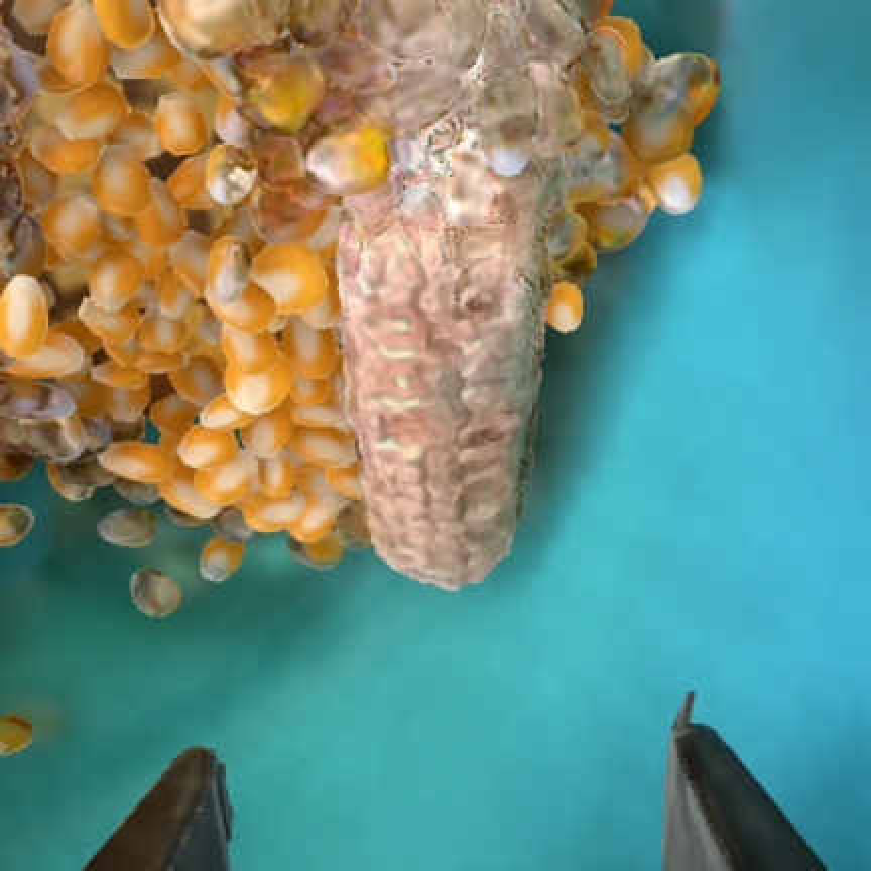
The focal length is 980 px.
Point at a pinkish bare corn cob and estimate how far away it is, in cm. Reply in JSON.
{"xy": [428, 444], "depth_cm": 14.9}
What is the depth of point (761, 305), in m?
0.154
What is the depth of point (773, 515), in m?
0.147
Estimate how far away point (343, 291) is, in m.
0.142
